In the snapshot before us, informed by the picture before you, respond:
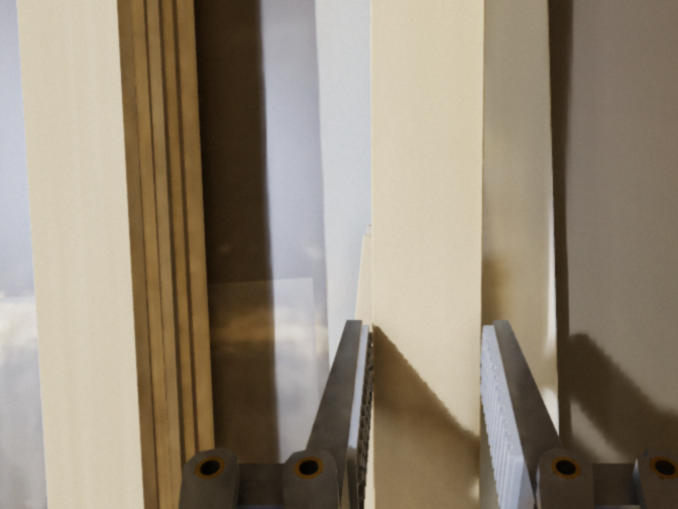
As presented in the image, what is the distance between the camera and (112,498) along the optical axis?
20.5 centimetres

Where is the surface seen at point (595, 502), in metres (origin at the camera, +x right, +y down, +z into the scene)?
(0.051, 0.050, 0.111)

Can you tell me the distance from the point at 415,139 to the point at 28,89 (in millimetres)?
129

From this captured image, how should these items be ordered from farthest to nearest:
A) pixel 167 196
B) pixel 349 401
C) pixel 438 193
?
pixel 167 196 → pixel 438 193 → pixel 349 401

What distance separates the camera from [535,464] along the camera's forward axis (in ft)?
0.40

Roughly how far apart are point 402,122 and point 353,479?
0.333ft

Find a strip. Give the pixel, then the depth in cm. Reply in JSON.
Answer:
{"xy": [191, 207], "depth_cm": 25.4}

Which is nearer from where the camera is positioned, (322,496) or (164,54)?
(322,496)

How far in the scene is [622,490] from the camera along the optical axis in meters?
0.11

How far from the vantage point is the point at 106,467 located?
20.5 cm

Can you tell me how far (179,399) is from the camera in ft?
0.79

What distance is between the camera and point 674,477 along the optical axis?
10.9cm

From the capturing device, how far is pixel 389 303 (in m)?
0.18

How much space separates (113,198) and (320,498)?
13.3 centimetres

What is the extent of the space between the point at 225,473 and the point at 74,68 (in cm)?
14.9

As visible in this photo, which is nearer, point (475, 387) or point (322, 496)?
point (322, 496)

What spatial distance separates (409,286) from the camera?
178mm

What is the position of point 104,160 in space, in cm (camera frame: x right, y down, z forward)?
(-7.6, -3.1, 20.5)
